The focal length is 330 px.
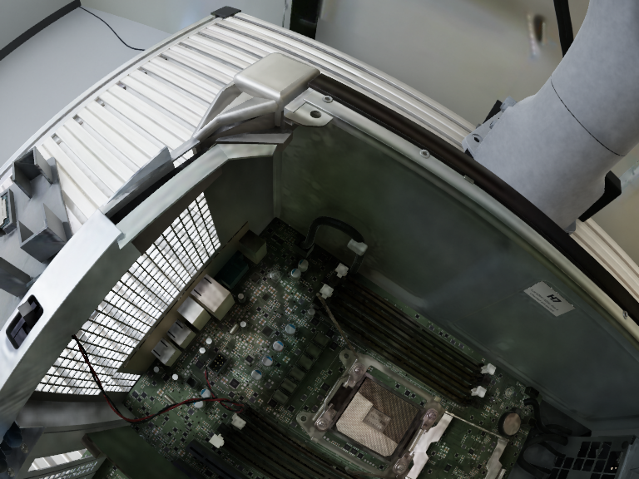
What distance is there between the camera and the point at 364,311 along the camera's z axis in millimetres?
249

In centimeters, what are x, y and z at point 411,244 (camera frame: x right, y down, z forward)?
(5.9, 0.3, 20.5)

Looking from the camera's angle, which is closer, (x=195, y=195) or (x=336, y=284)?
(x=195, y=195)

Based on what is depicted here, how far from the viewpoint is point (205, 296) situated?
21.4 centimetres

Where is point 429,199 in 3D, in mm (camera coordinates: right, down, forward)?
(58, -21, 166)

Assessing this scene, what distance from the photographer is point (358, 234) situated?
21.0 centimetres

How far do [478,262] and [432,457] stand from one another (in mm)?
161

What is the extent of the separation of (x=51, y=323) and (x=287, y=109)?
0.13 m

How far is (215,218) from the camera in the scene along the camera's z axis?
0.617 feet

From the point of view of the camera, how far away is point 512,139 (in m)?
0.29

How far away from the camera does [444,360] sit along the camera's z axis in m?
0.24

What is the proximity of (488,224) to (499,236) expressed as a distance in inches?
0.40

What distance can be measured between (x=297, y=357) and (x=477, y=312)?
13.5 cm

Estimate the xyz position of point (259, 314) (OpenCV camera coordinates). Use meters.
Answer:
(-0.046, 0.057, 0.241)

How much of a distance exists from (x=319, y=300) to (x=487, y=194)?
0.14m

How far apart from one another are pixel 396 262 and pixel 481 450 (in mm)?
180

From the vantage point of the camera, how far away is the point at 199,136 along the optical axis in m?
0.14

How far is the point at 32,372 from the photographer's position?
8.1 centimetres

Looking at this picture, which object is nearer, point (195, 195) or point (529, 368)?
point (195, 195)

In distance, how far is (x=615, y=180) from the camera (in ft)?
0.97
